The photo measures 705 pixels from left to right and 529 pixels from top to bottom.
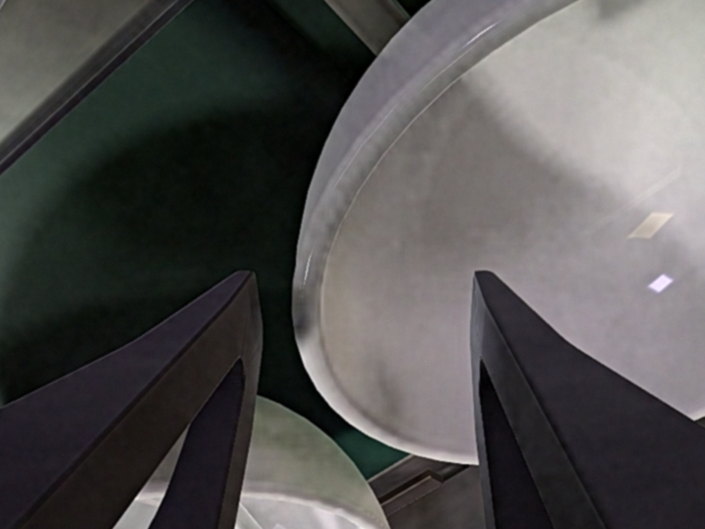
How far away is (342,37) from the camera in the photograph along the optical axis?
5.66 inches

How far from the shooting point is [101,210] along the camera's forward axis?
0.154 metres

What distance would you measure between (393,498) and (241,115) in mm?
167

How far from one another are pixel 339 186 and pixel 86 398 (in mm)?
39

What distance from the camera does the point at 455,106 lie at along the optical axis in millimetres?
137

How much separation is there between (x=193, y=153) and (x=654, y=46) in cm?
9.2

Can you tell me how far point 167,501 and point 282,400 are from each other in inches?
4.29

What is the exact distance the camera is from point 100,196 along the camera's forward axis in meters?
0.151

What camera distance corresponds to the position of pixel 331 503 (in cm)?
15.3

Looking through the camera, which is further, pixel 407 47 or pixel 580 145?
pixel 580 145

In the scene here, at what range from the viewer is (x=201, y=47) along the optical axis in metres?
0.132

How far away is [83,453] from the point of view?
63 mm

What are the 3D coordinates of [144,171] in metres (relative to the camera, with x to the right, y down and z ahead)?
(-0.041, -0.018, 0.149)

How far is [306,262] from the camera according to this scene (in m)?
0.103

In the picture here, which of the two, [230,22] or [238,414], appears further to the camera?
[230,22]

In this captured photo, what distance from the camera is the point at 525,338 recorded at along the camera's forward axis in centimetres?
8.6

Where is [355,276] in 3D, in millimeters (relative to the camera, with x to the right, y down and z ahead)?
(1, 2, 141)

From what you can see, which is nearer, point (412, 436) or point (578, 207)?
point (412, 436)

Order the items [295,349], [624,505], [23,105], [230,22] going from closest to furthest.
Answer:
[624,505]
[23,105]
[230,22]
[295,349]

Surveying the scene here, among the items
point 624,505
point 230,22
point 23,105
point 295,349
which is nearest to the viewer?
point 624,505

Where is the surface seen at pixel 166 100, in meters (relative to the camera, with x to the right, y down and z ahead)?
(-0.034, -0.030, 0.138)

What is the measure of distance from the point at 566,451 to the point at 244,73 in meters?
0.099

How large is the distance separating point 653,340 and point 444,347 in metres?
0.049
